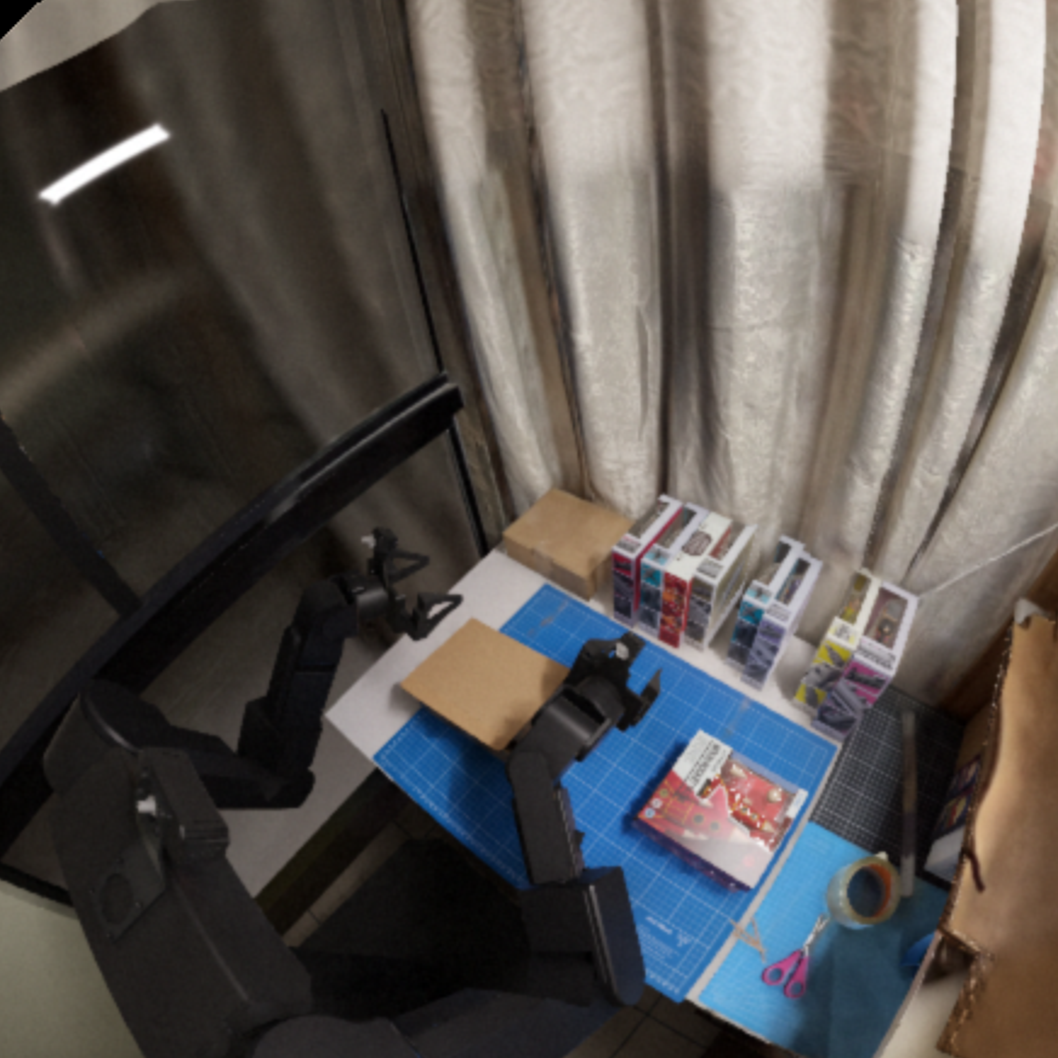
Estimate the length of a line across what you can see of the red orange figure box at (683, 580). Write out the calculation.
Actual size ≈ 22.9 cm
Edge pixels: (660, 640), (711, 512)
Size in pixels = √((711 − 660)² + (640 − 512)²) = 138 px
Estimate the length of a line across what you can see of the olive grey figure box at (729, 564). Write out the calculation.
Actual size ≈ 21.1 cm
Edge pixels: (684, 632), (756, 524)
Size in pixels = √((756 − 684)² + (632 − 524)²) = 130 px
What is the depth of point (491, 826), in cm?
72.7
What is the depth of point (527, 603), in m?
0.988
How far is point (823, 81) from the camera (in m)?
0.323
